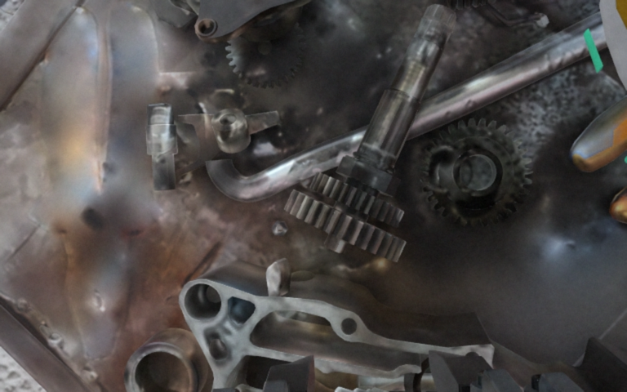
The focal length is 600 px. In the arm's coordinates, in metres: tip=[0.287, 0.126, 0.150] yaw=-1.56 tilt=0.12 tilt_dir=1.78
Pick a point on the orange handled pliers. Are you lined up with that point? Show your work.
Orange handled pliers: pixel (591, 142)
Going straight down, the gripper lands at: (382, 299)
Error right in the image ≈ 0.107 m
Error up in the image ≈ 0.078 m
Image right, in the arm's axes = (cos(yaw), sin(yaw)) = (cos(-1.56), sin(-1.56)) = (0.011, -1.000)
Image up, in the arm's axes = (-sin(yaw), cos(yaw)) = (1.000, 0.011)
Move = error right × image right + error up × image up = 0.107 × (0.011, -1.000) + 0.078 × (1.000, 0.011) = (0.079, -0.106) m
Goal = tip + move = (0.287, 0.126) + (0.079, -0.106) = (0.366, 0.020) m
Distance to move = √(0.079² + (-0.106)²) = 0.132 m
Lined up (within 0.02 m)? 0.132 ≥ 0.02, so no
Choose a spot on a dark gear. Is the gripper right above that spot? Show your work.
Dark gear: pixel (446, 171)
Going straight down, the gripper lands at: (382, 299)
Error right in the image ≈ 0.038 m
Error up in the image ≈ 0.068 m
Image right, in the arm's axes = (cos(yaw), sin(yaw)) = (cos(-1.56), sin(-1.56)) = (0.011, -1.000)
Image up, in the arm's axes = (-sin(yaw), cos(yaw)) = (1.000, 0.011)
Move = error right × image right + error up × image up = 0.038 × (0.011, -1.000) + 0.068 × (1.000, 0.011) = (0.068, -0.037) m
Goal = tip + move = (0.287, 0.126) + (0.068, -0.037) = (0.355, 0.089) m
Distance to move = √(0.068² + (-0.037)²) = 0.077 m
Lined up (within 0.02 m)? 0.077 ≥ 0.02, so no
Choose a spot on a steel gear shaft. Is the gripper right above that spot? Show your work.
Steel gear shaft: pixel (416, 66)
Going straight down, the gripper lands at: (382, 299)
Error right in the image ≈ 0.024 m
Error up in the image ≈ 0.120 m
Image right, in the arm's axes = (cos(yaw), sin(yaw)) = (cos(-1.56), sin(-1.56)) = (0.011, -1.000)
Image up, in the arm's axes = (-sin(yaw), cos(yaw)) = (1.000, 0.011)
Move = error right × image right + error up × image up = 0.024 × (0.011, -1.000) + 0.120 × (1.000, 0.011) = (0.120, -0.023) m
Goal = tip + move = (0.287, 0.126) + (0.120, -0.023) = (0.407, 0.103) m
Distance to move = √(0.120² + (-0.023)²) = 0.122 m
Lined up (within 0.02 m)? 0.122 ≥ 0.02, so no
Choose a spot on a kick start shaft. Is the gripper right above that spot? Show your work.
Kick start shaft: pixel (544, 18)
Going straight down, the gripper lands at: (382, 299)
Error right in the image ≈ 0.090 m
Error up in the image ≈ 0.142 m
Image right, in the arm's axes = (cos(yaw), sin(yaw)) = (cos(-1.56), sin(-1.56)) = (0.011, -1.000)
Image up, in the arm's axes = (-sin(yaw), cos(yaw)) = (1.000, 0.011)
Move = error right × image right + error up × image up = 0.090 × (0.011, -1.000) + 0.142 × (1.000, 0.011) = (0.143, -0.088) m
Goal = tip + move = (0.287, 0.126) + (0.143, -0.088) = (0.430, 0.038) m
Distance to move = √(0.143² + (-0.088)²) = 0.168 m
Lined up (within 0.02 m)? 0.168 ≥ 0.02, so no
